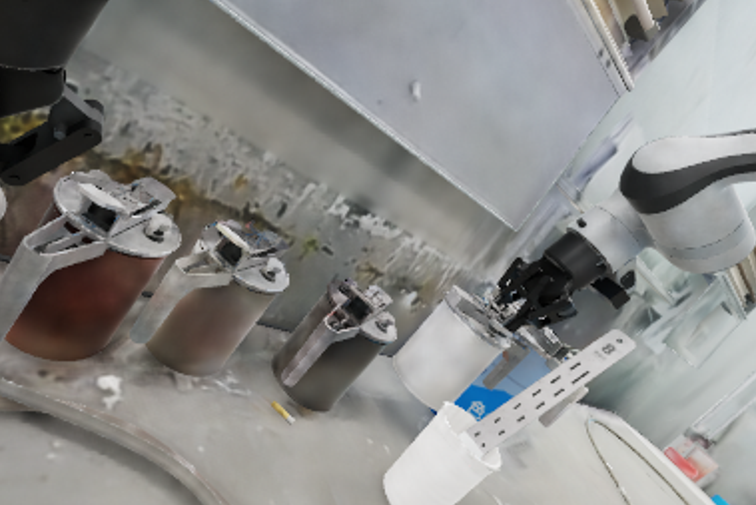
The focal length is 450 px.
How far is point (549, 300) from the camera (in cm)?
63.6
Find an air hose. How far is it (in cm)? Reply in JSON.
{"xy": [160, 452], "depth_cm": 37.4}
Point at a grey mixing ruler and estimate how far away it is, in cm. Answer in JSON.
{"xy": [599, 358], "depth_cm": 57.0}
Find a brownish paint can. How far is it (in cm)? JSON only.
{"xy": [218, 268], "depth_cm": 46.4}
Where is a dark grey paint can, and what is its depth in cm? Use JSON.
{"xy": [330, 340], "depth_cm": 49.4}
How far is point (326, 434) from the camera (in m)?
0.563
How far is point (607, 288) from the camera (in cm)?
64.8
